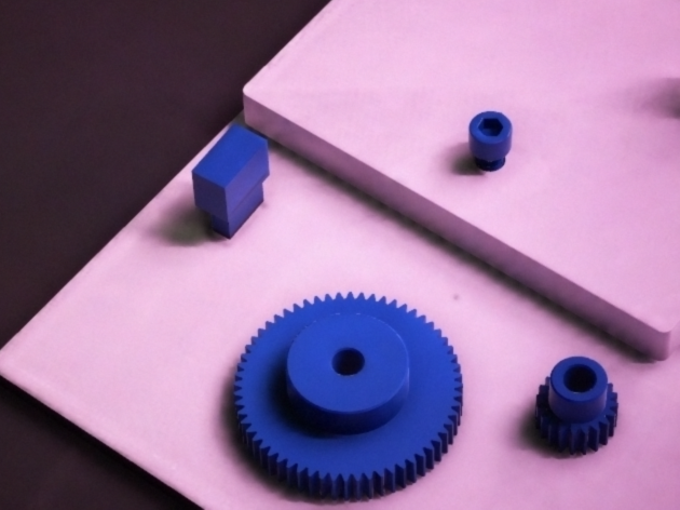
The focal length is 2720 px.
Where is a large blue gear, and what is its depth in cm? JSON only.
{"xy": [359, 432], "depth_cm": 73.1}
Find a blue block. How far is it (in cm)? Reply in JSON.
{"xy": [247, 165], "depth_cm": 77.2}
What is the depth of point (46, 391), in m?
0.757
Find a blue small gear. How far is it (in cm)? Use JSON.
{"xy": [566, 399], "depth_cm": 72.3}
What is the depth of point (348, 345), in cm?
73.7
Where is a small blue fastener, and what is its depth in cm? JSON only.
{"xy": [483, 139], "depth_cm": 77.0}
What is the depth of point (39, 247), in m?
0.797
